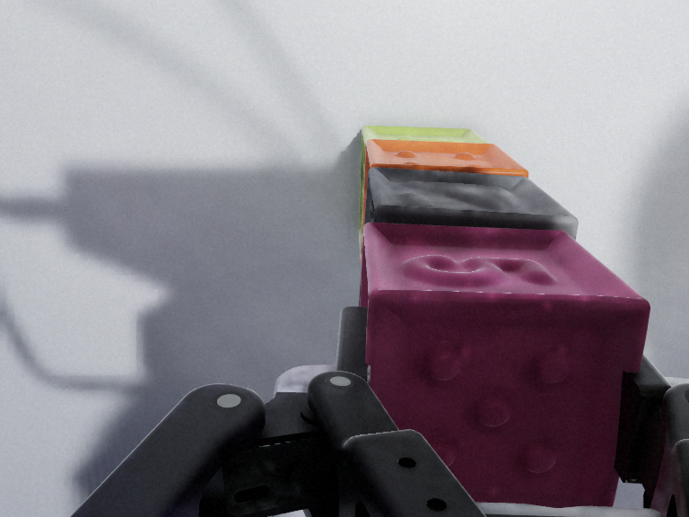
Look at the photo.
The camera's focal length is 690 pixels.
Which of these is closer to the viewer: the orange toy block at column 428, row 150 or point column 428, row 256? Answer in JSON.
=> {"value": "point column 428, row 256"}
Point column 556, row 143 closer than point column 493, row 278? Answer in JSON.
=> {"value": false}
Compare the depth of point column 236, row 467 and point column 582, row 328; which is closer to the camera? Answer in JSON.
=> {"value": "point column 236, row 467"}
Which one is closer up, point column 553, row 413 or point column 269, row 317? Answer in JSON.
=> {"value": "point column 553, row 413"}
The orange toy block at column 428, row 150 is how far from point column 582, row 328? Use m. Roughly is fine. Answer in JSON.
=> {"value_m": 0.15}
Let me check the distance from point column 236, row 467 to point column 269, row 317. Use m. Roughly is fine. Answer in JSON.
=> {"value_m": 0.25}
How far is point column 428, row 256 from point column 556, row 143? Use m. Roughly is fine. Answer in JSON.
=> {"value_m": 0.20}
